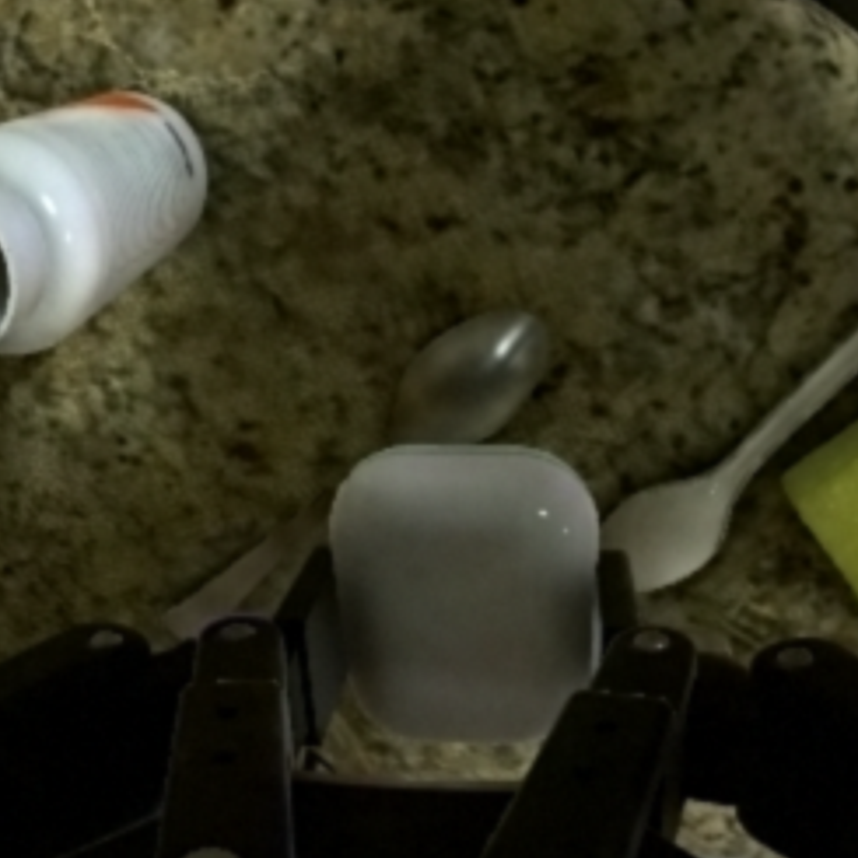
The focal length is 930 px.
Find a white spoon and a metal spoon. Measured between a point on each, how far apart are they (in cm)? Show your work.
White spoon: pixel (681, 516), depth ≈ 28.4 cm
Metal spoon: pixel (457, 390), depth ≈ 26.7 cm
Offset in the image plane ≈ 7.9 cm
Depth offset = 28.4 − 26.7 = 1.7 cm
Straight-line distance = √(offset in the image plane² + depth offset²) = √(7.9² + 1.7²) = 8.1 cm
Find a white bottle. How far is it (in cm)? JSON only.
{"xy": [19, 260], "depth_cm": 16.0}
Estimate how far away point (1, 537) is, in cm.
29.4
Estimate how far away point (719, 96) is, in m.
0.254
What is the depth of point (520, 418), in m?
0.285
